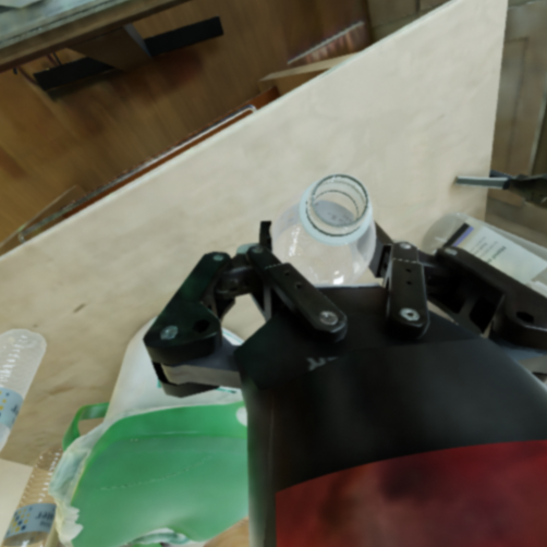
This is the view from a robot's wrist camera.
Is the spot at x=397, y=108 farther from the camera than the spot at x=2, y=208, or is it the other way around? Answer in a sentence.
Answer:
The spot at x=2, y=208, it's more distant.
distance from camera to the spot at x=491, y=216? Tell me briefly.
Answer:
91.4 centimetres.
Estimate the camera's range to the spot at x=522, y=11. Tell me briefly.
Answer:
57.1 centimetres from the camera.
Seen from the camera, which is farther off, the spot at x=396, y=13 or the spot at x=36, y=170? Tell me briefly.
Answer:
Probably the spot at x=36, y=170.
